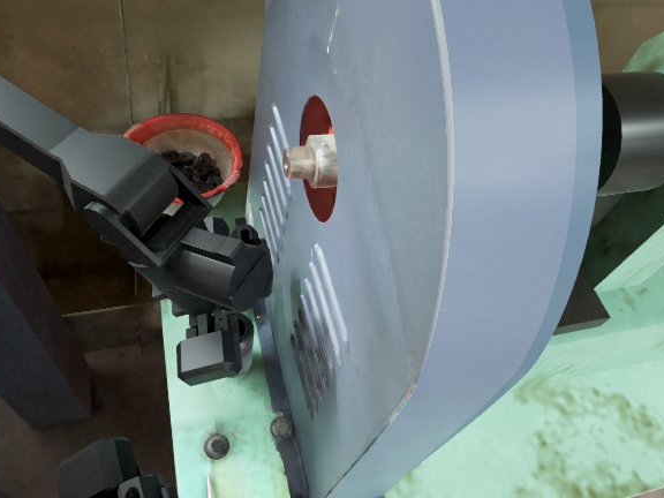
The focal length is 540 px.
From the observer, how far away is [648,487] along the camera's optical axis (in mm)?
739

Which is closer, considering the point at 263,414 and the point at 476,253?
the point at 476,253

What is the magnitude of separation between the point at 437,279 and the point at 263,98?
1.409ft

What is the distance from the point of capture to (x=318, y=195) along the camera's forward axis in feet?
2.159

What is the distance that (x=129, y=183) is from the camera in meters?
0.422

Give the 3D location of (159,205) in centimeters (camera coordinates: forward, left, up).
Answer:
(44.3, 14.1, 3.6)

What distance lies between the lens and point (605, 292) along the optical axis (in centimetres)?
71.0

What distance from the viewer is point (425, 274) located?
0.307 metres

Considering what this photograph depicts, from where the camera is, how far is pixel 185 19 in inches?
35.08

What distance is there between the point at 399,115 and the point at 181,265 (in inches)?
9.26

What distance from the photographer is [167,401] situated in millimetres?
1457

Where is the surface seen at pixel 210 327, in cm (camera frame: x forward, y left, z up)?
(56.0, 12.6, -8.1)

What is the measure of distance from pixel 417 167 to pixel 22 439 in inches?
56.34

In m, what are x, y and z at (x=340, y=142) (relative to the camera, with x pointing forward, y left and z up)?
(0.413, -0.006, 0.081)

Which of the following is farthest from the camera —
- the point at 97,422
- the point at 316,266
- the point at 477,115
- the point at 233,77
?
the point at 97,422

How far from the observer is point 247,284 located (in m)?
0.457

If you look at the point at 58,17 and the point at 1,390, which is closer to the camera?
the point at 58,17

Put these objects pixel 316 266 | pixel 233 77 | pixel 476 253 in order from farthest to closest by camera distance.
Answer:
pixel 233 77 > pixel 316 266 > pixel 476 253

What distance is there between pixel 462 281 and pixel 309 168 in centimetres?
20.6

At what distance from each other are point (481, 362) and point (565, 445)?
1.669 feet

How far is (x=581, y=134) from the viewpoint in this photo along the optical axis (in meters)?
0.287

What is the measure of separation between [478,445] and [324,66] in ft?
1.799
